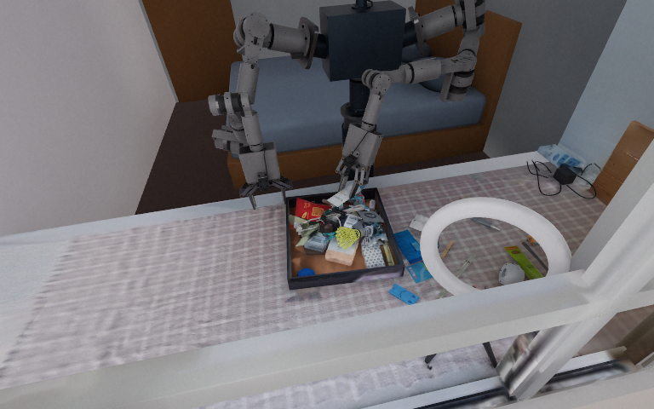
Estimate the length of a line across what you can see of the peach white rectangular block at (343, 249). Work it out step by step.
Real span ≈ 8.2 cm
Edge pixels: (328, 245), (355, 252)
Apparent span = √((355 − 328)² + (252 − 245)²) = 28 px
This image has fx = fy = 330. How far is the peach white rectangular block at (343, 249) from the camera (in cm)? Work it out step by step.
Distance from the camera = focal length × real span / apparent span = 330 × 8.2 / 28 = 96.6 cm
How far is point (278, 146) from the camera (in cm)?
233.3
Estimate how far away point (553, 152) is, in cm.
132.0
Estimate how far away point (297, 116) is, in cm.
230.3
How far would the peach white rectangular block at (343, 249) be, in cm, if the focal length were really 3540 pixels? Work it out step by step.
Distance from the camera = focal length × real span / apparent span = 3540 × 8.2 / 28 = 1036.7 cm
